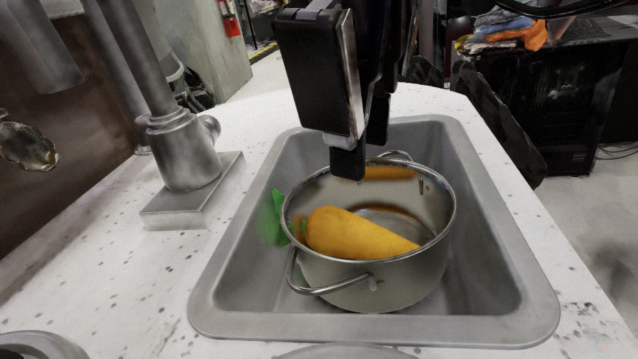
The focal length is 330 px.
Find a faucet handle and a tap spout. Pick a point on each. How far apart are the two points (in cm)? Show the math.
Faucet handle: at (215, 126), depth ≈ 29.3 cm
Tap spout: at (53, 76), depth ≈ 14.2 cm
Gap in the image plane ≈ 2.2 cm
Depth gap = 29.3 − 14.2 = 15.1 cm
Distance = √(gap in the image plane² + depth gap²) = √(2.2² + 15.1²) = 15.3 cm
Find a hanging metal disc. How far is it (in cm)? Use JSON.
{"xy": [32, 158], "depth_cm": 22.6}
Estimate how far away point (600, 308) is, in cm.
14.6
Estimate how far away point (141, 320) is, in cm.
18.1
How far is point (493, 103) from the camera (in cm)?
89.4
